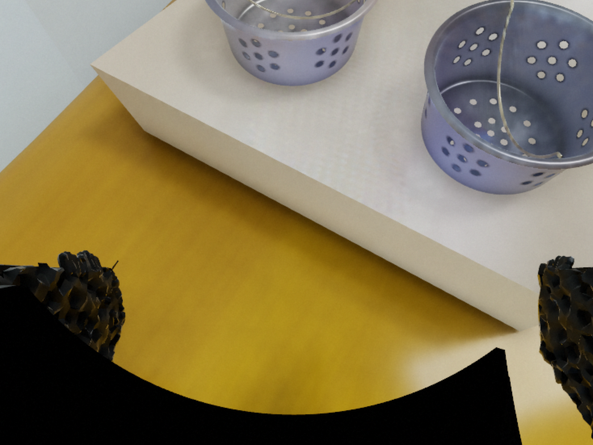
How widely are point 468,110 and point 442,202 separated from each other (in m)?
0.05

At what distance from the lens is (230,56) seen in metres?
0.20

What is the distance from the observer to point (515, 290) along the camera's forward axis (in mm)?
167

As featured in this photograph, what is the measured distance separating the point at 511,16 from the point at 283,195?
12.2 cm

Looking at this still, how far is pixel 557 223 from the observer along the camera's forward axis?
169 mm

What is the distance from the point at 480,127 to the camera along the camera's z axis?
0.610ft

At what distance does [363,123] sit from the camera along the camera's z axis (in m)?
0.19

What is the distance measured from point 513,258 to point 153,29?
0.620 feet

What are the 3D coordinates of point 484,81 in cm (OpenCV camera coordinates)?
(8.4, -6.3, 19.6)

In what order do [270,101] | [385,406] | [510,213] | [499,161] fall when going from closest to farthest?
[385,406] < [499,161] < [510,213] < [270,101]

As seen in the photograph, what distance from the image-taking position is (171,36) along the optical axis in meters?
0.21

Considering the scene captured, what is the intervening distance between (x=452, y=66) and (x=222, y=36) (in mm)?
106

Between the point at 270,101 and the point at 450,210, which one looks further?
the point at 270,101

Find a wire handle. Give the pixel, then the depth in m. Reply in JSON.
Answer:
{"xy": [498, 99], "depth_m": 0.176}

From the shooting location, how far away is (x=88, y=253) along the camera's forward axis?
84 millimetres

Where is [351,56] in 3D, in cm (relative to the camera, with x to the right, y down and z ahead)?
(2.5, -7.5, 19.8)

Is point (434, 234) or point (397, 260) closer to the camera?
point (434, 234)

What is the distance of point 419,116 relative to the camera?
189mm
